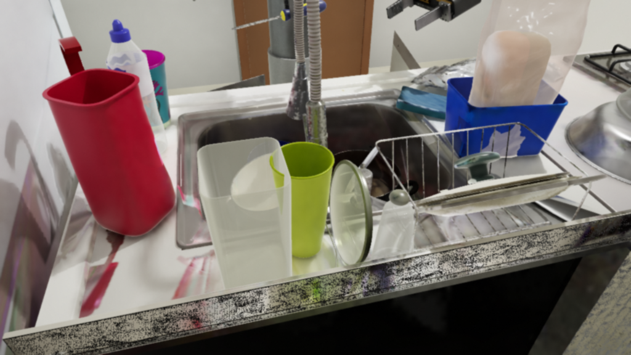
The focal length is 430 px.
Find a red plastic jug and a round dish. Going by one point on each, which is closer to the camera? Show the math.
Red plastic jug: at (132, 182), depth ≈ 57.0 cm
Round dish: at (461, 203), depth ≈ 50.2 cm
Comparison: 50.2 < 57.0
Answer: round dish
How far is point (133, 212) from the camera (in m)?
0.59
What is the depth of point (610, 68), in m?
1.02
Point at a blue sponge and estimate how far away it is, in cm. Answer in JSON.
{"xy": [408, 98], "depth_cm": 90.0}
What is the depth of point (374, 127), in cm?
98.7
